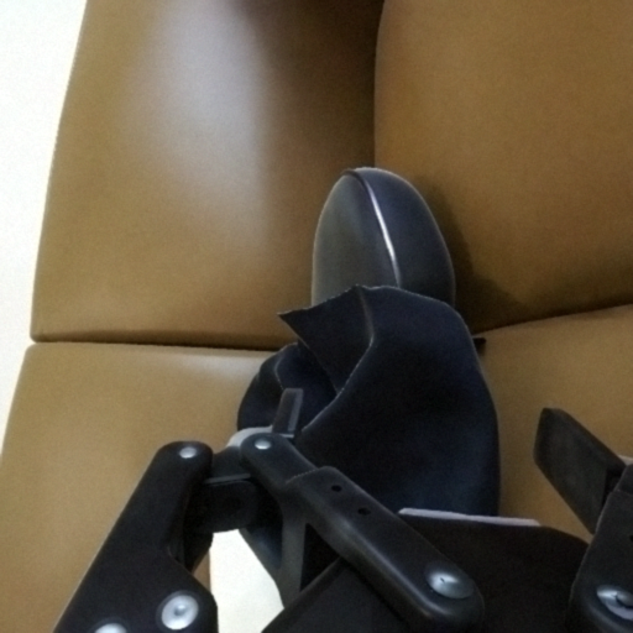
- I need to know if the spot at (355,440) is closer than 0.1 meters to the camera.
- No.
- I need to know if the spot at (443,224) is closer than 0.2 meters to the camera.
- No.
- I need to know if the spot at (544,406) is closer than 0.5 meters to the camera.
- Yes.
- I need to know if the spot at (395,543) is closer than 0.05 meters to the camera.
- No.
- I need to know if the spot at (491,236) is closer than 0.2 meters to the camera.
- No.
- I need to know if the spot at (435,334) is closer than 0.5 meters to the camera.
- Yes.
